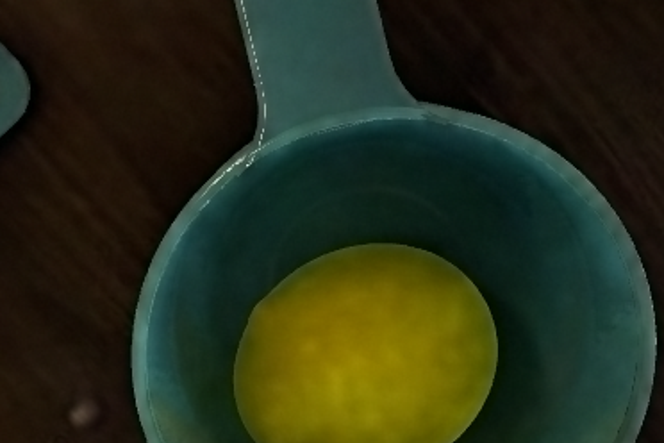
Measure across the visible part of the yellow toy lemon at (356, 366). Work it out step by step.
Real size ≈ 5.2 cm
Opposite edges: (244, 423), (485, 302)
Size in the image = √((485 - 244)² + (423 - 302)²) = 270 px
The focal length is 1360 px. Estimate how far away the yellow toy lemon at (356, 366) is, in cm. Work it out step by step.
Distance from the camera = focal length × real size / size in the image = 1360 × 5.2 / 270 = 26.2 cm
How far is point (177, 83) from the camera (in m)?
0.28
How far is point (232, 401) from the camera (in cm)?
28.5
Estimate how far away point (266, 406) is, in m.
0.26
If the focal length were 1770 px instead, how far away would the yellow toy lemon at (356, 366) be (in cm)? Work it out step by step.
Distance from the camera = focal length × real size / size in the image = 1770 × 5.2 / 270 = 34.1 cm
